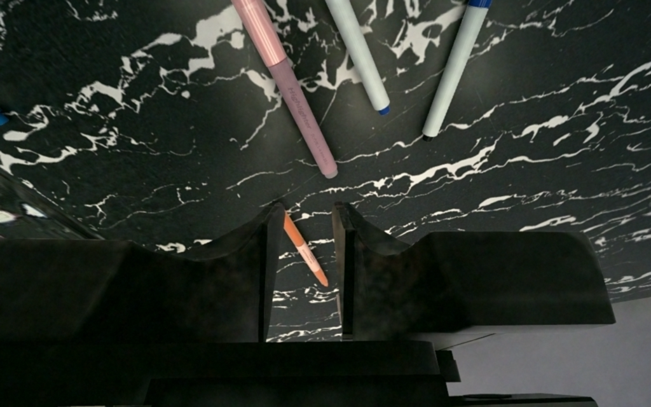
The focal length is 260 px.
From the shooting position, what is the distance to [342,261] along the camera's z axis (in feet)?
0.350

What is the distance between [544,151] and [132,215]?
0.328 meters

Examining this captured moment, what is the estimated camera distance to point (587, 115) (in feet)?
0.574

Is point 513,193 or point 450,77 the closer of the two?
point 450,77

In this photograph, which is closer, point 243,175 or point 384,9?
point 384,9

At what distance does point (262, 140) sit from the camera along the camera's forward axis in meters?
0.170

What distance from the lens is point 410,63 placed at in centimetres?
14.3

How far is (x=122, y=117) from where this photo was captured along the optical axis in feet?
0.501

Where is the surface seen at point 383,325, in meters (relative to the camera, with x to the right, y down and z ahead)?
(0.014, 0.029, 0.061)

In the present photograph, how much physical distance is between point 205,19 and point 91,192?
0.156m

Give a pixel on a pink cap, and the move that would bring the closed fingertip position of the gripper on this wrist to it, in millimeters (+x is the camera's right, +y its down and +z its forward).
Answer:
(275, 54), offset (-15, -69, -16)

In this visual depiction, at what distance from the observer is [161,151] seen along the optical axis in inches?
6.71

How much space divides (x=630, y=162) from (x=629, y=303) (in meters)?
0.470

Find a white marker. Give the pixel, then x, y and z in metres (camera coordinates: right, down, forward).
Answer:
[462, 56], at (0.071, -0.076, 0.133)

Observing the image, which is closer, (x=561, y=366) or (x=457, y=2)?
(x=457, y=2)

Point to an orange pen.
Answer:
[305, 248]

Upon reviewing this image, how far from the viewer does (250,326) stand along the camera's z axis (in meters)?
0.094

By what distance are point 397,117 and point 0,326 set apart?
0.573ft

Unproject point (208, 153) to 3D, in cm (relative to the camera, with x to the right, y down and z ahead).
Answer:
(-8.0, -3.4, 17.4)

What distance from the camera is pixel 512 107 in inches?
6.57
